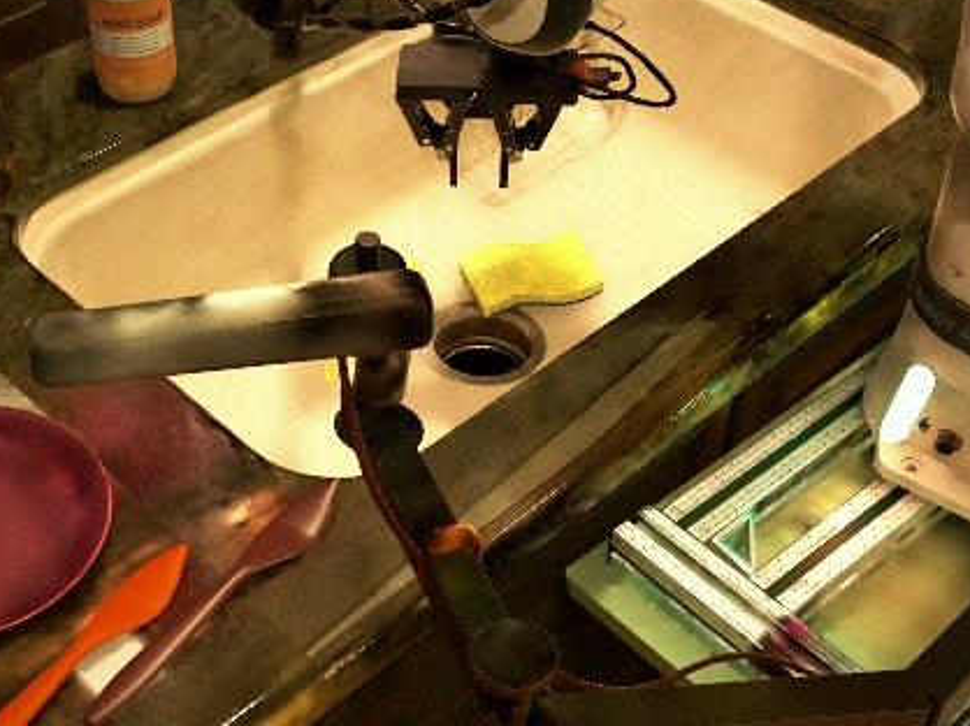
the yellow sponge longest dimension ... 0.4 feet
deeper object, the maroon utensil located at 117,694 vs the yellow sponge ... the yellow sponge
